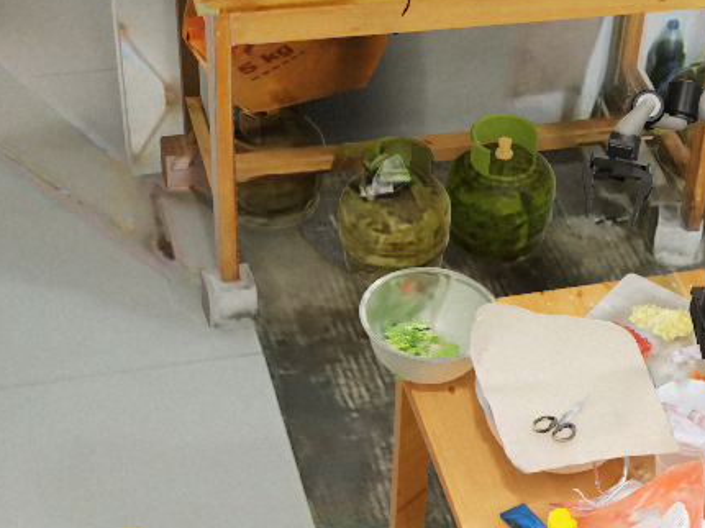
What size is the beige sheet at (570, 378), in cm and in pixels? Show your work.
True size ≈ 27.4 cm
Endpoints: (483, 391), (647, 368)
Apparent size = sqrt((647 - 483)^2 + (391 - 368)^2) = 166 px
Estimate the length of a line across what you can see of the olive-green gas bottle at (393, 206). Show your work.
True size ≈ 26.2 cm
Endpoints: (339, 220), (447, 193)
Apparent size = sqrt((447 - 339)^2 + (220 - 193)^2) = 111 px
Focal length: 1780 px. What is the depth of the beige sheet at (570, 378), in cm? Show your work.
Depth = focal length * true size / apparent size = 1780 * 27.4 / 166 = 293.8 cm
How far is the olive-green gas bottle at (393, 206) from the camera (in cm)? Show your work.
Depth = focal length * true size / apparent size = 1780 * 26.2 / 111 = 420.1 cm
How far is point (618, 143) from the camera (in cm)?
291.5
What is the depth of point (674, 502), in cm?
263.0
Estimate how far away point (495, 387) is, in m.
2.779
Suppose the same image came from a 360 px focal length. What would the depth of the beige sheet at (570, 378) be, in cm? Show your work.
Depth = focal length * true size / apparent size = 360 * 27.4 / 166 = 59.4 cm
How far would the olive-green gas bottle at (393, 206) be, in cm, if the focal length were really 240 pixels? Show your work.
Depth = focal length * true size / apparent size = 240 * 26.2 / 111 = 56.6 cm
